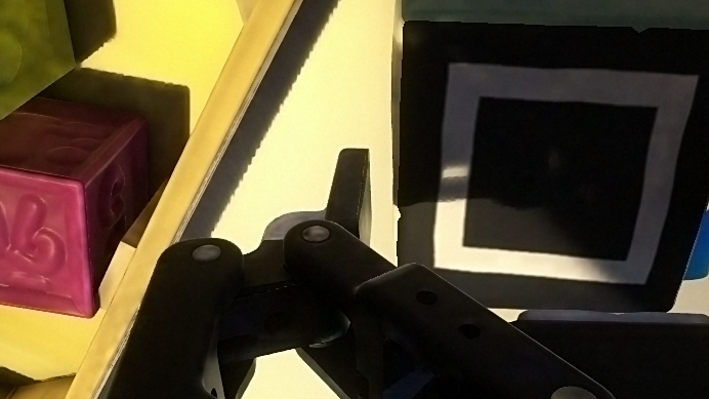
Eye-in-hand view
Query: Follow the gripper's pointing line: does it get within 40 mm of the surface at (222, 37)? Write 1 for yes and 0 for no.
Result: 0
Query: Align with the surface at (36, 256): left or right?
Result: left
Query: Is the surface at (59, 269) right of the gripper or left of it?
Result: left
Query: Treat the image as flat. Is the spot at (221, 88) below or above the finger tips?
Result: above
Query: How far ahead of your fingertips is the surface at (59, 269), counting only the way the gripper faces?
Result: approx. 15 mm
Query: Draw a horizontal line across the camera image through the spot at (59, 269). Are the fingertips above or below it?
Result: above
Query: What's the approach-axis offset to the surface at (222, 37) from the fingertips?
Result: approx. 67 mm
